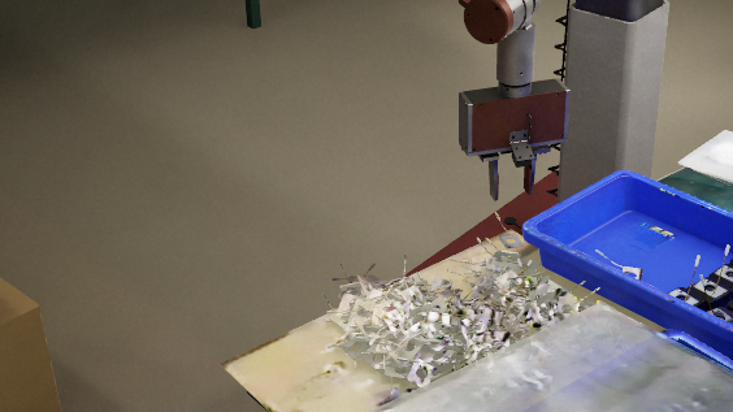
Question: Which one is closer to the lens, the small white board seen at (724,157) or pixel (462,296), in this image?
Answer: pixel (462,296)

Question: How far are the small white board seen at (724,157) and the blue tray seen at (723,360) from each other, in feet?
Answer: 2.1 ft

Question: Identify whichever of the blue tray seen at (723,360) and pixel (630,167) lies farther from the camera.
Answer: pixel (630,167)

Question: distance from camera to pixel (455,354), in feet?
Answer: 5.0 ft

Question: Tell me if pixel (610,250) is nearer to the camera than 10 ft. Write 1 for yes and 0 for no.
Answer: 1

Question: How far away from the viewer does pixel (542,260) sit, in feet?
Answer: 5.7 ft

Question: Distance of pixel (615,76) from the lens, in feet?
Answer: 7.1 ft

